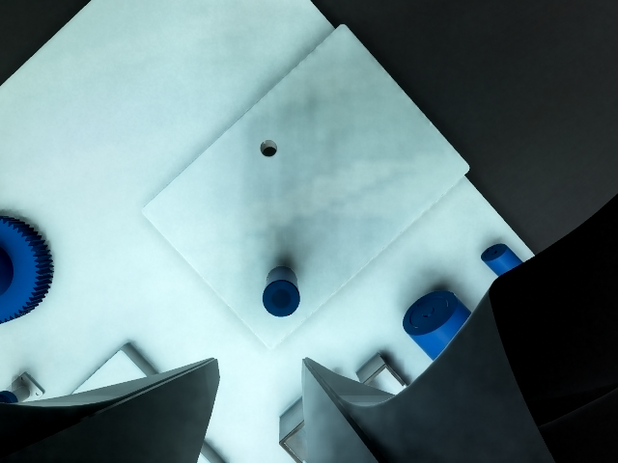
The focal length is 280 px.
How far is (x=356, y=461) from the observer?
3.6cm

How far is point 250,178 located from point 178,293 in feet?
0.268

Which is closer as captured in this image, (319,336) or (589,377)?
(589,377)

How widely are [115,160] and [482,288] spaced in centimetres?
23.2

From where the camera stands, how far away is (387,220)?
6.19 inches

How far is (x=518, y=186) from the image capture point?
18.5 cm

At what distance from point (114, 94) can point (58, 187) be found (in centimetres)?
6.4

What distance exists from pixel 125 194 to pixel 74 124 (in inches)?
1.95

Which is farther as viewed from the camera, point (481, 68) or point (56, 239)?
point (481, 68)

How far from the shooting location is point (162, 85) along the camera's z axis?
156mm

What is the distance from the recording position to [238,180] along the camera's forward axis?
0.488ft

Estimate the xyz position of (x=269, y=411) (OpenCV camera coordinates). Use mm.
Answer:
(-25, 110, 168)

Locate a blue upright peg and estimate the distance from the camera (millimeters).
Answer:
[278, 297], 117 millimeters

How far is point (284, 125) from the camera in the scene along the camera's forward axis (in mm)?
150

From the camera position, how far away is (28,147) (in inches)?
5.88

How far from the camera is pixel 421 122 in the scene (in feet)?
0.516

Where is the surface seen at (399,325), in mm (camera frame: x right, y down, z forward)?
(53, 57, 174)
